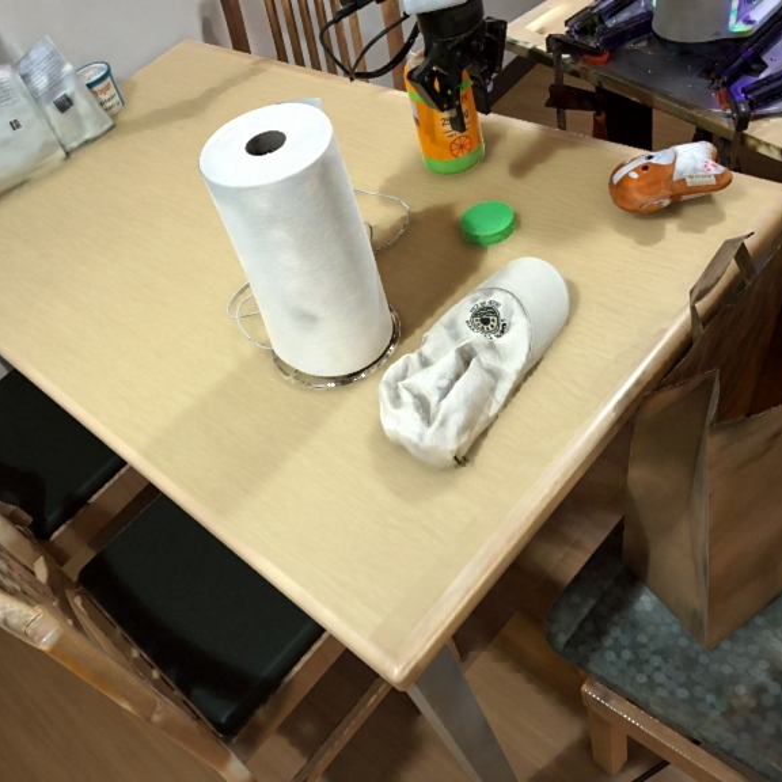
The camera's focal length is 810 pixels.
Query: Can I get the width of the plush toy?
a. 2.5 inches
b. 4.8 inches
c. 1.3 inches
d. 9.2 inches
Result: a
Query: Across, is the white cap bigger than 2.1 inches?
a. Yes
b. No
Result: a
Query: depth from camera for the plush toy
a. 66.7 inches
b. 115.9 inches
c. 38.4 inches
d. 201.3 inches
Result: c
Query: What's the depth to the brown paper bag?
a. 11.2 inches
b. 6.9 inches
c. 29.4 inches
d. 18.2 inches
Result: c
